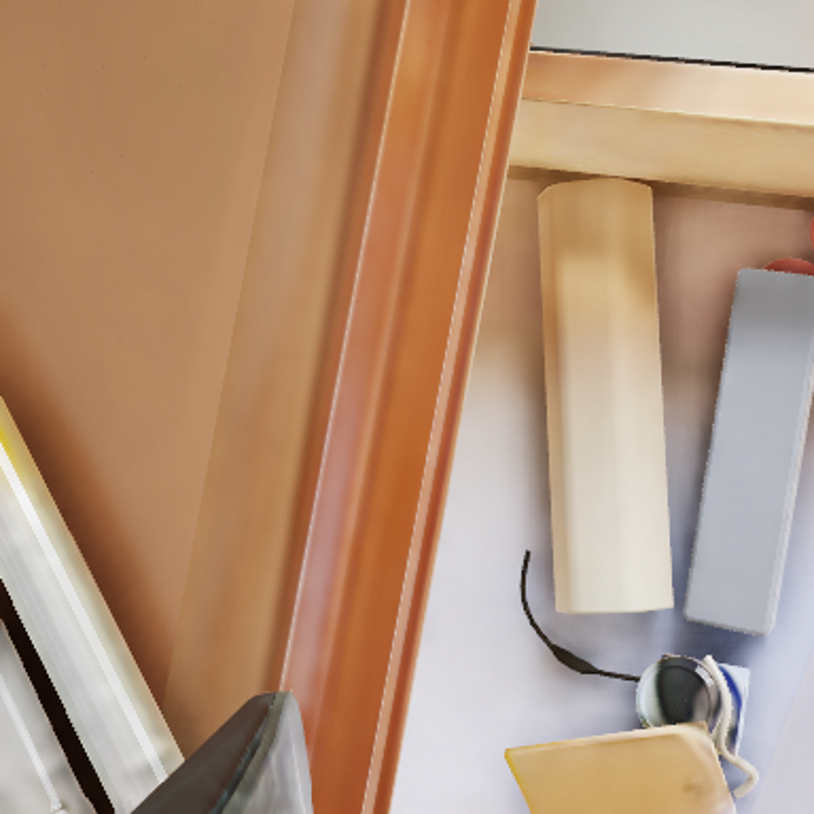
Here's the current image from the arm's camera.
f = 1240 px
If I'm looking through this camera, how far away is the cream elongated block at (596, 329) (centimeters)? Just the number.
36.1
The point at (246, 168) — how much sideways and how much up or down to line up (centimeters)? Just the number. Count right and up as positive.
[-3.7, 2.5]
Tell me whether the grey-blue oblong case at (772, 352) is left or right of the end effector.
right
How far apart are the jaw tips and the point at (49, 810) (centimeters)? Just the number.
6.9
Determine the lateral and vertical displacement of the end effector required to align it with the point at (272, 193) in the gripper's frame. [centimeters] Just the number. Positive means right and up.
[-3.3, 2.3]
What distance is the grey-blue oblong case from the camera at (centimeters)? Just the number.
36.3
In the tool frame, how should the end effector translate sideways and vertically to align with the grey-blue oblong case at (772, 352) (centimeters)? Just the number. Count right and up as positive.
[6.5, -9.4]
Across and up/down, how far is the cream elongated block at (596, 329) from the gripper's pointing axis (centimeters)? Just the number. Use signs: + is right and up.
[1.3, -8.7]
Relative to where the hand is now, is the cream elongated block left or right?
right
